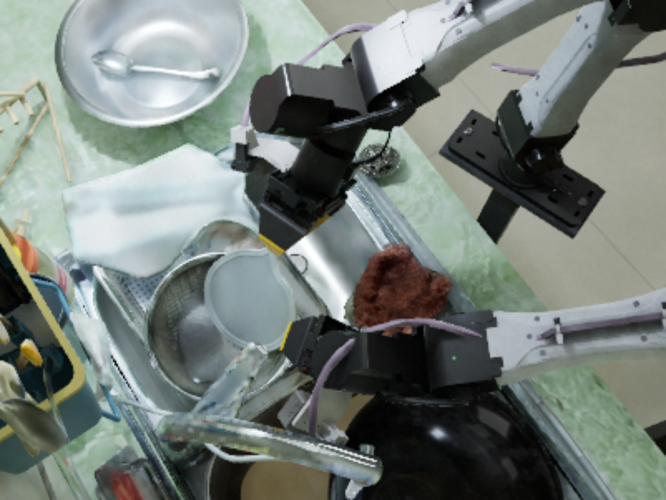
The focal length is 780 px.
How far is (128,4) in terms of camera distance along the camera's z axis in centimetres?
111.1

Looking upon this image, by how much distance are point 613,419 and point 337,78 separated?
0.534 m

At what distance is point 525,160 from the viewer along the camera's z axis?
94.6 centimetres

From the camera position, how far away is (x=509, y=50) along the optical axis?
2130 mm

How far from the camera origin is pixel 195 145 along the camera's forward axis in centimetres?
107.3

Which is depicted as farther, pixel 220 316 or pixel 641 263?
pixel 641 263

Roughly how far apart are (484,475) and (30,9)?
91.4 cm

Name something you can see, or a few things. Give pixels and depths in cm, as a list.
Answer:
- large steel basin [176, 15]: 113.6 cm
- white sheet [153, 196]: 101.2 cm

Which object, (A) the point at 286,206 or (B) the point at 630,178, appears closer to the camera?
(A) the point at 286,206

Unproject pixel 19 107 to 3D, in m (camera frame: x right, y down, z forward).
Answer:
(-0.443, -0.202, 1.087)

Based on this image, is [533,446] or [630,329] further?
[533,446]

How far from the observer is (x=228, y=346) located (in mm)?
992

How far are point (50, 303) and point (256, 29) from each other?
0.537 meters

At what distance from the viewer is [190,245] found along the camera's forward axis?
1.003 meters

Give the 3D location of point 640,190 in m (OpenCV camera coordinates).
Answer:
(0.769, -0.149, 1.984)

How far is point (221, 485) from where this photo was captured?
101.1 centimetres

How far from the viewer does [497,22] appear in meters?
0.686
